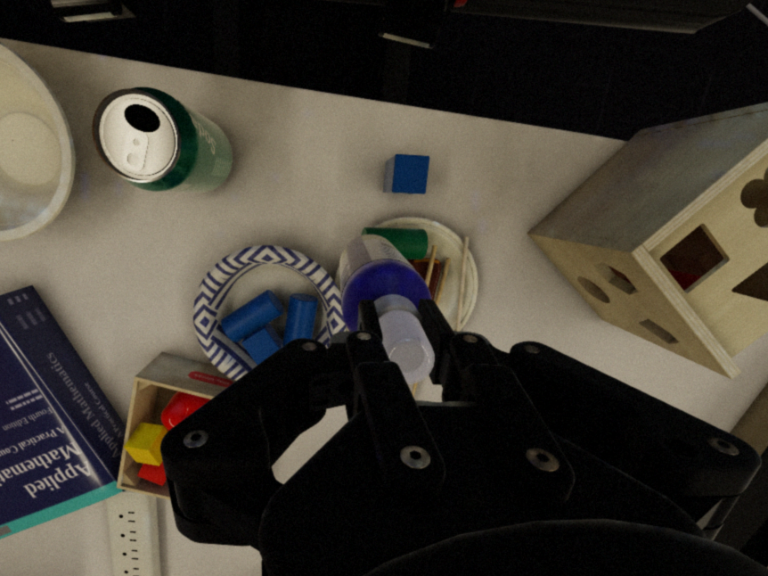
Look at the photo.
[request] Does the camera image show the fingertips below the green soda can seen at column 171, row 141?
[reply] yes
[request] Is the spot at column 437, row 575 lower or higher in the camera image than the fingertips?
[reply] lower
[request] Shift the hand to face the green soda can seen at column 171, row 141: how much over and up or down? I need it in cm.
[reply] left: 13.3 and up: 7.5
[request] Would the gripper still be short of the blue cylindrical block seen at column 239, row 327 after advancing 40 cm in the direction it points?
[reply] no
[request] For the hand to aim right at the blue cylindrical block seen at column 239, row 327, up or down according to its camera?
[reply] down
